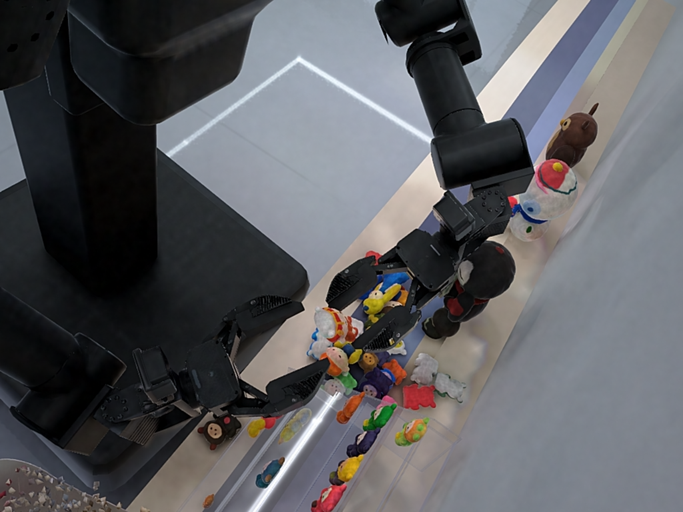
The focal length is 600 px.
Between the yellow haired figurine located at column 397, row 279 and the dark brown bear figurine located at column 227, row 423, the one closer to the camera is the dark brown bear figurine.
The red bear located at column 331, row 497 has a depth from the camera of 71.3 centimetres.
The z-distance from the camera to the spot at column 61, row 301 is 110.5 centimetres.
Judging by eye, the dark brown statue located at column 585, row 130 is 126.9 centimetres from the camera.
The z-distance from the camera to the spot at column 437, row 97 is 84.9 centimetres.
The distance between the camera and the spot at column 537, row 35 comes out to 172.6 centimetres.
